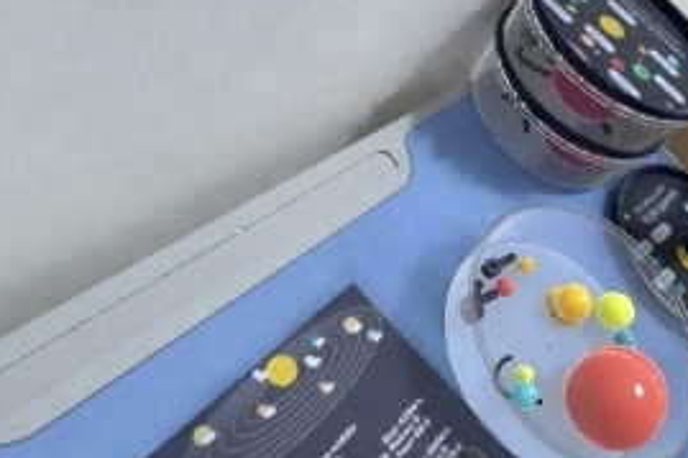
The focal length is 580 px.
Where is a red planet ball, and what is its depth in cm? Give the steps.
Location: (612, 395)
Opposite edges: (580, 434), (652, 363)
Apparent size = sqrt((652 - 580)**2 + (434 - 363)**2) = 101 px
Actual size ~ 4.5 cm
Depth = focal length * actual size / apparent size = 580 * 4.5 / 101 = 25.8 cm
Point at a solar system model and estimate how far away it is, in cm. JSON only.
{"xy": [668, 213], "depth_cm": 37.9}
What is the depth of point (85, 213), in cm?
21.7
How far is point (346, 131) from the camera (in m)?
0.351
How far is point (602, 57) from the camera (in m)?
0.307
